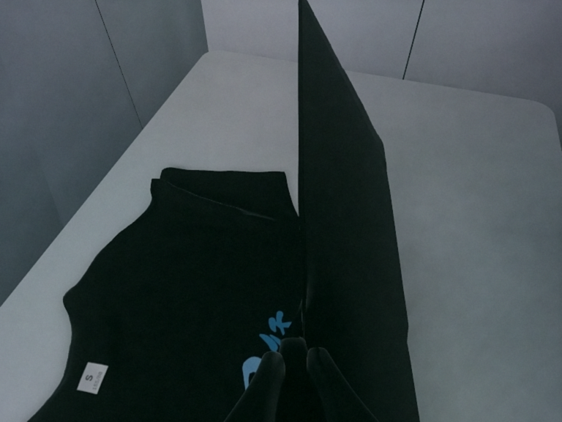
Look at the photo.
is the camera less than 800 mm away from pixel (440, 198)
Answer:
yes
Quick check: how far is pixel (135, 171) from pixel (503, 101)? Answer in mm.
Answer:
582
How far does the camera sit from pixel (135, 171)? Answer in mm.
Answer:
549
